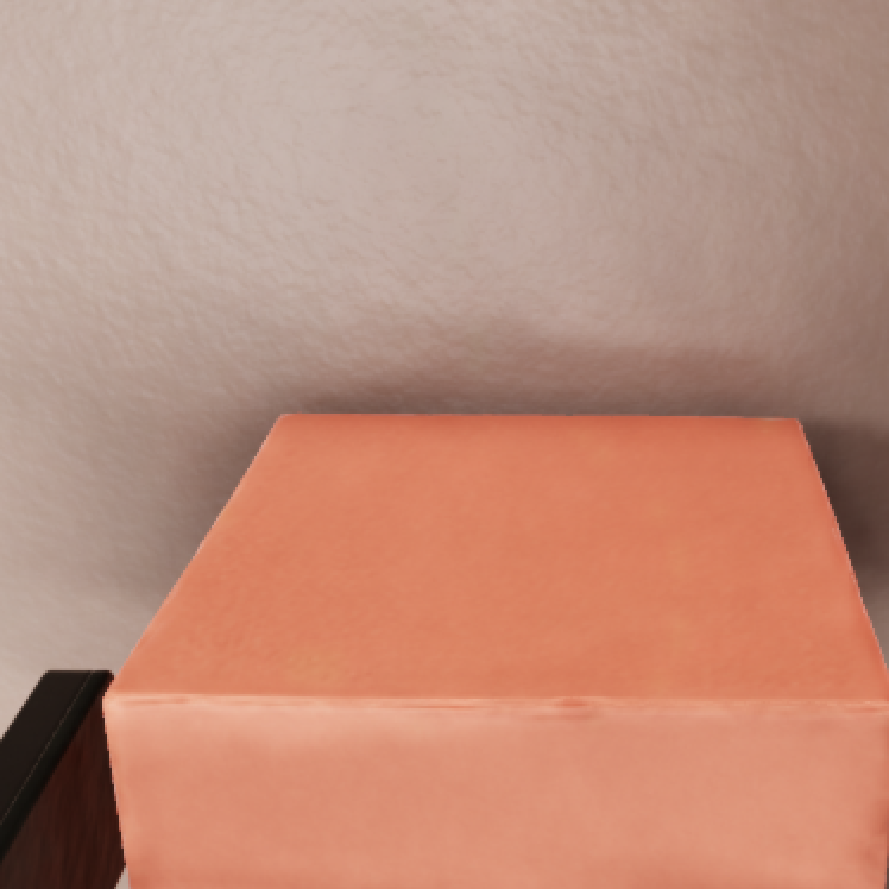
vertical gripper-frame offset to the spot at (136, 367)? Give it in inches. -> 1.2 up
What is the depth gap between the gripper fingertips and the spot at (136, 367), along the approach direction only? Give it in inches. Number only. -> 0.8
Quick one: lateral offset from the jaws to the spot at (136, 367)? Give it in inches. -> 1.9 to the left
